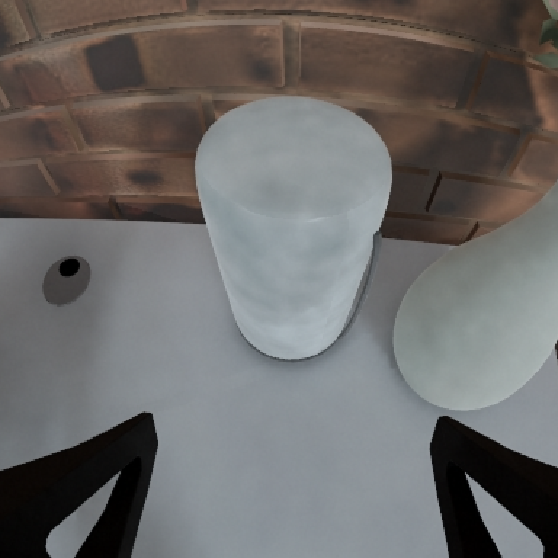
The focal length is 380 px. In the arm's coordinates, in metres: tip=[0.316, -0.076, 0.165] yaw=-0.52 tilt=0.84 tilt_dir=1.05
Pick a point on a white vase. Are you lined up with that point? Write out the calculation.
White vase: at (545, 260)
Going straight down, the gripper lands at: (288, 456)
Error right in the picture ≈ 0.114 m
Error up in the picture ≈ 0.071 m
Picture right, in the arm's axes = (cos(yaw), sin(yaw)) = (cos(-0.52), sin(-0.52)) = (0.868, -0.497)
Picture up, in the arm's axes = (-sin(yaw), cos(yaw)) = (0.497, 0.868)
Move = error right × picture right + error up × picture up = 0.114 × (0.868, -0.497) + 0.071 × (0.497, 0.868) = (0.134, 0.005) m
Target = tip + move = (0.316, -0.076) + (0.134, 0.005) = (0.450, -0.071) m
Length of the move = √(0.134² + 0.005²) = 0.134 m
Lined up (within 0.02 m)? 0.134 ≥ 0.02, so no
